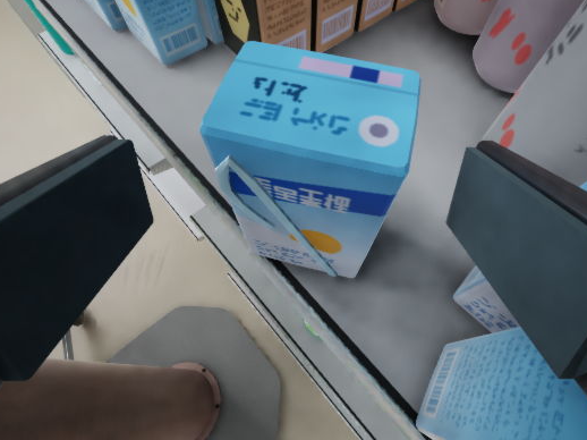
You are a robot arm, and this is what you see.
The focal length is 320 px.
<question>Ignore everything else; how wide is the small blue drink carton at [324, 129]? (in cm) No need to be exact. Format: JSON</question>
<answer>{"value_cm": 5}</answer>
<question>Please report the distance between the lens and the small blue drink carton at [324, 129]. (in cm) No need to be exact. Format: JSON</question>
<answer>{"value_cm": 7}</answer>
